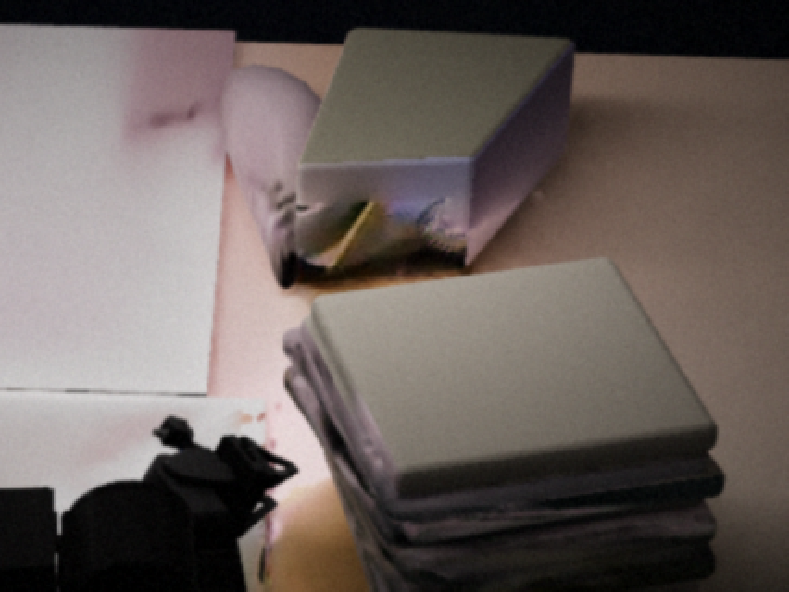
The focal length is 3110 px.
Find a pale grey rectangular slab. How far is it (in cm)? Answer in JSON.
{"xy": [547, 383], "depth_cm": 344.7}
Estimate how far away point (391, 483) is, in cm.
336.6
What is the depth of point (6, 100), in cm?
445.0
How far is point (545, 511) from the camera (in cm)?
340.0
